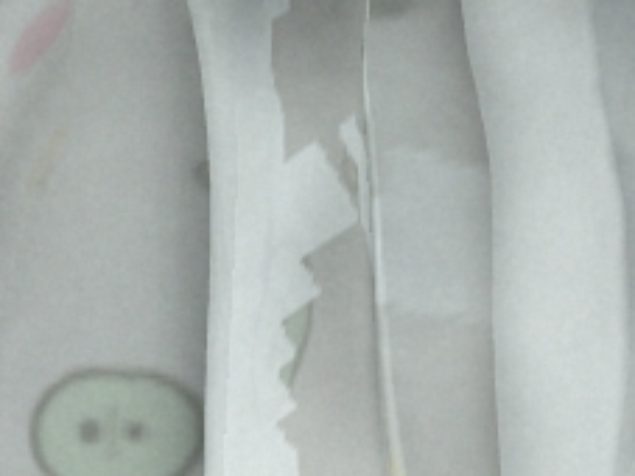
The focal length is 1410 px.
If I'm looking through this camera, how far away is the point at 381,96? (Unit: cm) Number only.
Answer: 13.9
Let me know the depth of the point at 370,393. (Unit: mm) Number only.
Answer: 150
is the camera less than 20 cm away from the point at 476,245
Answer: yes
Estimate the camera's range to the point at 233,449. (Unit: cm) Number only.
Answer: 15.7
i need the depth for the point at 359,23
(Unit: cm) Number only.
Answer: 14.7
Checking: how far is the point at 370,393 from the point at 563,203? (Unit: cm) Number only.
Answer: 2.9
